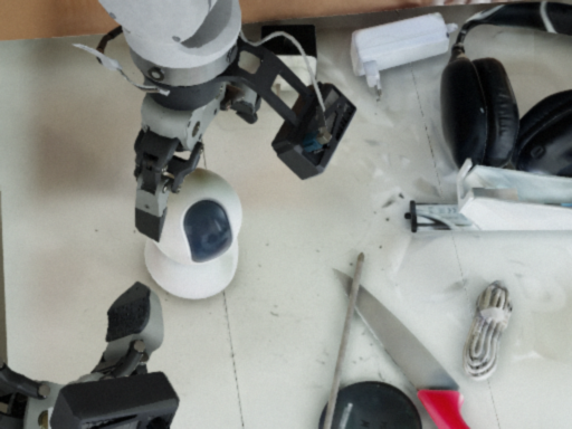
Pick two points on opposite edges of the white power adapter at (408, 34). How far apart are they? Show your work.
Actual span ~ 9.7 cm
Edges: (356, 75), (437, 12)
Span in pixels = sqrt((437 - 356)**2 + (75 - 12)**2) = 103 px
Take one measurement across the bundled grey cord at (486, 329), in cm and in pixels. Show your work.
Actual span ~ 2.7 cm
Edges: (471, 326), (502, 334)
Span in pixels = sqrt((502 - 471)**2 + (334 - 326)**2) = 32 px
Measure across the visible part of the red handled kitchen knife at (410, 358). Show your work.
Actual span ~ 3.0 cm
Edges: (398, 367), (426, 348)
Span in pixels = sqrt((426 - 398)**2 + (367 - 348)**2) = 34 px
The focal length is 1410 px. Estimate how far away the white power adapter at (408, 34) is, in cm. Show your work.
Depth = focal length * actual span / span in pixels = 1410 * 9.7 / 103 = 132.8 cm
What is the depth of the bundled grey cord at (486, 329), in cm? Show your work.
Depth = focal length * actual span / span in pixels = 1410 * 2.7 / 32 = 119.0 cm
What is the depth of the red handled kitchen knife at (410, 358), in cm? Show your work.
Depth = focal length * actual span / span in pixels = 1410 * 3.0 / 34 = 124.4 cm
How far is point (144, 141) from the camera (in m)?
1.02
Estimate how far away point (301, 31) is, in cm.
132.5
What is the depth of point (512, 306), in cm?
121.4
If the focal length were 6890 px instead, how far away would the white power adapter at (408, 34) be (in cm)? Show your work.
Depth = focal length * actual span / span in pixels = 6890 * 9.7 / 103 = 648.9 cm
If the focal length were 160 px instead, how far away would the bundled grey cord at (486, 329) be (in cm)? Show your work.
Depth = focal length * actual span / span in pixels = 160 * 2.7 / 32 = 13.5 cm
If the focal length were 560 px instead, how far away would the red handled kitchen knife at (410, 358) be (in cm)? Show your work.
Depth = focal length * actual span / span in pixels = 560 * 3.0 / 34 = 49.4 cm
